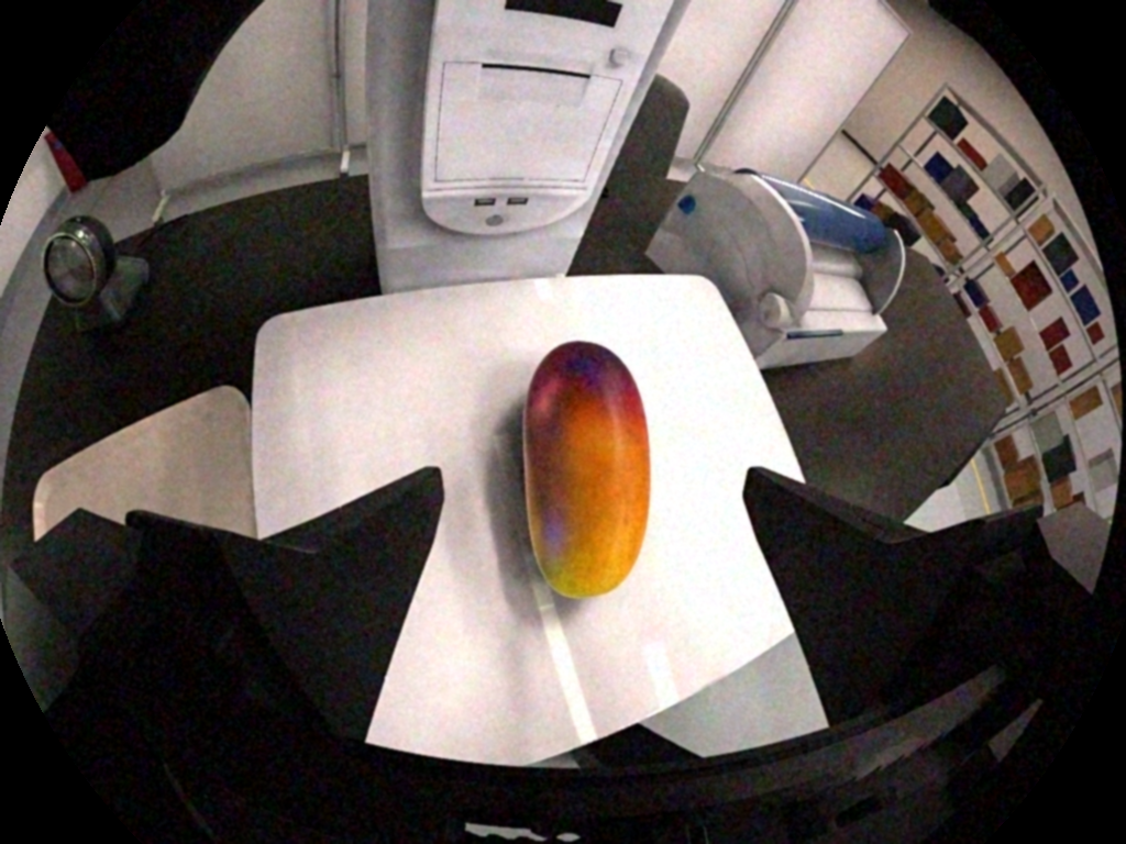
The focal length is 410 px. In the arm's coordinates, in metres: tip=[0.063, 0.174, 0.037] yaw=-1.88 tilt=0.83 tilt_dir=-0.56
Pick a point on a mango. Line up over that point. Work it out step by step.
Mango: at (566, 453)
Spot straight below the gripper: (542, 529)
Offset right in the image ~ 0.007 m
Offset up in the image ~ 0.032 m
Image right, in the arm's axes = (cos(yaw), sin(yaw)) = (cos(-1.88), sin(-1.88)) = (-0.304, -0.953)
Image up, in the arm's axes = (-sin(yaw), cos(yaw)) = (0.953, -0.304)
Move = offset right * image right + offset up * image up = 0.007 * (-0.304, -0.953) + 0.032 * (0.953, -0.304) = (0.028, -0.016) m
Target = tip + move = (0.063, 0.174) + (0.028, -0.016) = (0.091, 0.158) m
Length of the move = sqrt(0.028**2 + (-0.016)**2) = 0.032 m
Lined up before moving (within 0.02 m)? 0.032 >= 0.02, so no
